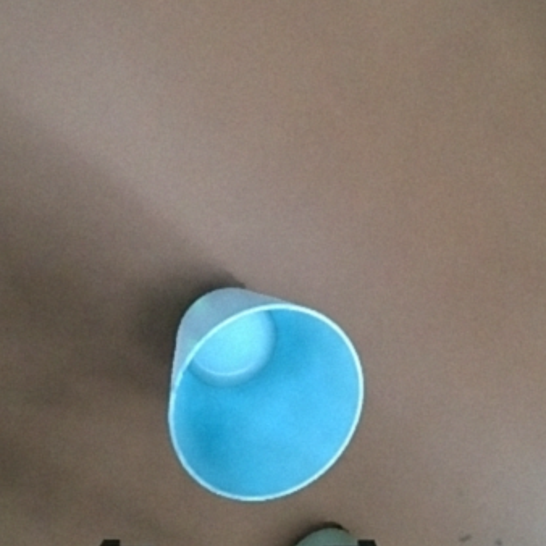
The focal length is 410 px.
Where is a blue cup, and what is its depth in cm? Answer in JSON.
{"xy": [272, 378], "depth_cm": 22.4}
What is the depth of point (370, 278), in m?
0.259
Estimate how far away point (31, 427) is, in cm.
21.2
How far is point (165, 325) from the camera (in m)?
0.226
